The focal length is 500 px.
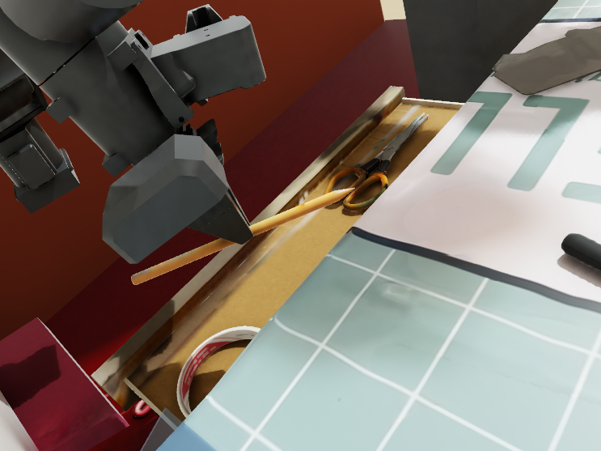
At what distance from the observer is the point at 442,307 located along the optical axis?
273 mm

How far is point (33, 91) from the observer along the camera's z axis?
47.2 cm

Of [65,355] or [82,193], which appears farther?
[82,193]

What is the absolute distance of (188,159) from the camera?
8.65 inches

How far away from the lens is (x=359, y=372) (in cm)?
25.9

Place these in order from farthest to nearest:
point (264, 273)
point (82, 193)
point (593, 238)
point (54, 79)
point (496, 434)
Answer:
point (82, 193), point (264, 273), point (593, 238), point (54, 79), point (496, 434)

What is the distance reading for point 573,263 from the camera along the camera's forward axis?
0.887 feet

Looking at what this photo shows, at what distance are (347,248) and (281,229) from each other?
0.603 ft

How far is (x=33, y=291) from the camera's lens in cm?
101.6

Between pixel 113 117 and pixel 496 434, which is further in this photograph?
pixel 113 117

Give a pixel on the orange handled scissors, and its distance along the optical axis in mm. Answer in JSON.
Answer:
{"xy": [399, 142], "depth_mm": 542}

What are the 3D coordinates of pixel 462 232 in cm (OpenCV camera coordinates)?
(9.5, 0.4, 30.8)

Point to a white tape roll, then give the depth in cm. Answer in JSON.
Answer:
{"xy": [218, 337], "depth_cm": 40.3}

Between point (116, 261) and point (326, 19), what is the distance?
0.908 metres

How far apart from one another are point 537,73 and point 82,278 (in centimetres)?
99.1

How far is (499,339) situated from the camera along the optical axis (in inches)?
9.87

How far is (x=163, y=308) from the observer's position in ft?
1.464

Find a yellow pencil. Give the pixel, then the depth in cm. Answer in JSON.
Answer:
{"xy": [144, 276], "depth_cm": 34.1}

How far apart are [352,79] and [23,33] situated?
1.283m

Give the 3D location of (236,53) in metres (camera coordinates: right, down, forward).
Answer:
(-0.034, -0.091, 0.264)
